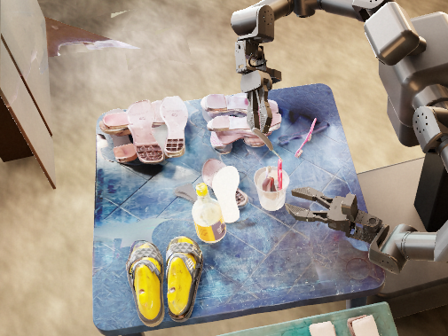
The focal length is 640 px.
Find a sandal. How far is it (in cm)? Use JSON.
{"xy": [146, 297], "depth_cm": 178.6}
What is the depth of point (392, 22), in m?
1.651
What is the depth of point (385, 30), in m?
1.661
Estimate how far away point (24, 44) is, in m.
3.094
